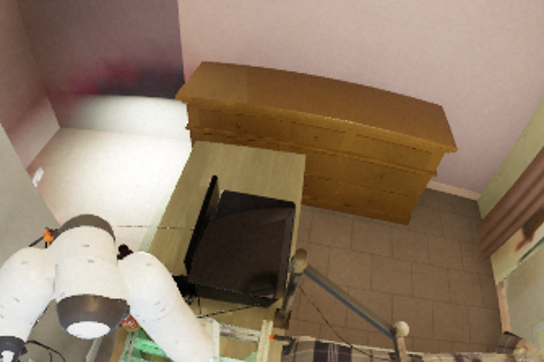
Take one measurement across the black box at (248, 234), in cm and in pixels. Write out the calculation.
Real size ≈ 44.0 cm
Edges: (226, 301), (261, 196)
Size in pixels = √((261 - 226)² + (301 - 196)²) = 111 px
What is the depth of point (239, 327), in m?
1.175
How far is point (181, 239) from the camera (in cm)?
138.8
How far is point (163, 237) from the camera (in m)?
1.388
